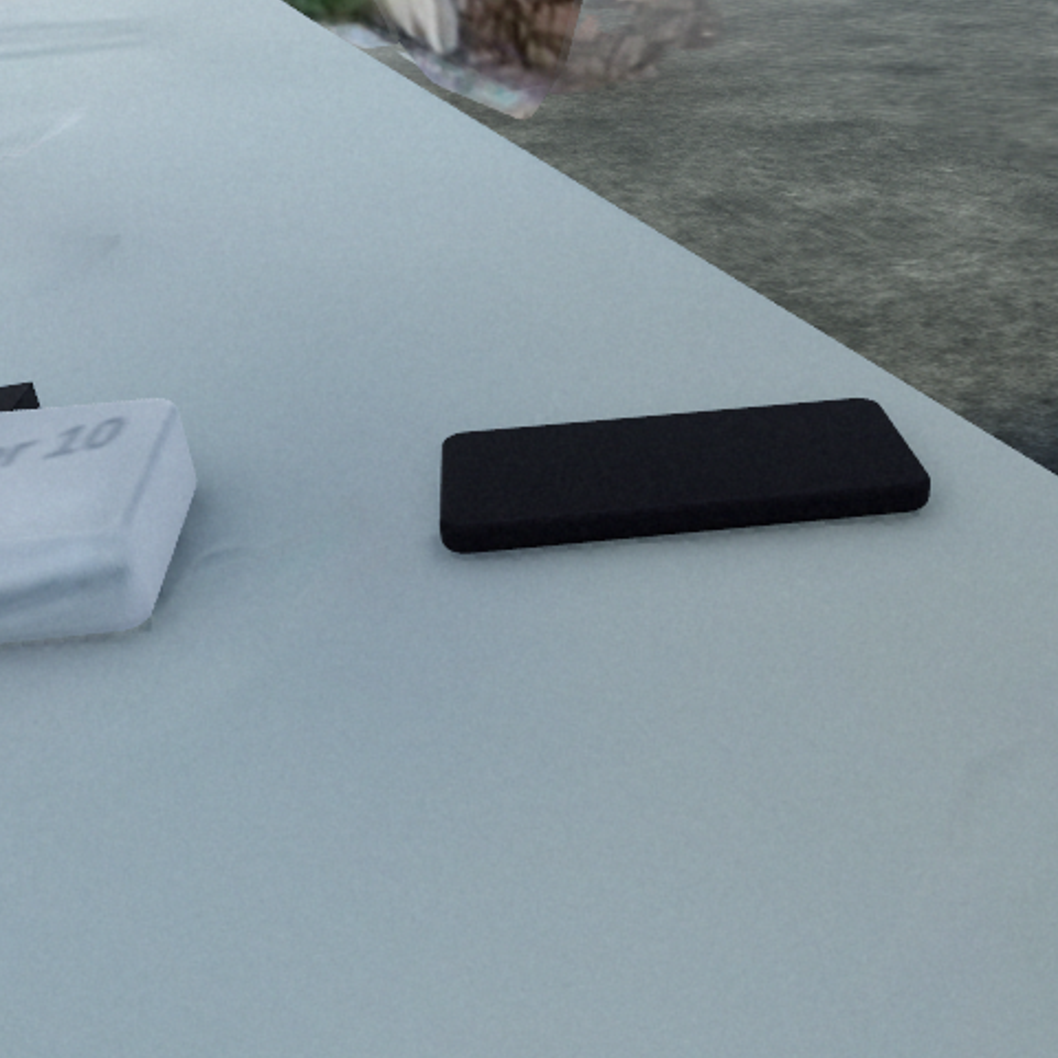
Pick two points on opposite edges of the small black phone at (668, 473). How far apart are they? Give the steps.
Real size ≈ 13.8 cm
Opposite edges: (440, 495), (911, 450)
Size in the image = √((911 - 440)² + (495 - 450)²) = 473 px
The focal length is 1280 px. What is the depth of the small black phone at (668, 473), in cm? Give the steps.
Depth = focal length × real size / size in the image = 1280 × 13.8 / 473 = 37.3 cm
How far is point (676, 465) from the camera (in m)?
0.377
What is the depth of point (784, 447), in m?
0.384
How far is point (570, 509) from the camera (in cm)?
35.6
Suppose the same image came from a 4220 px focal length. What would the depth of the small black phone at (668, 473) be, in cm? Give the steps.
Depth = focal length × real size / size in the image = 4220 × 13.8 / 473 = 123.1 cm
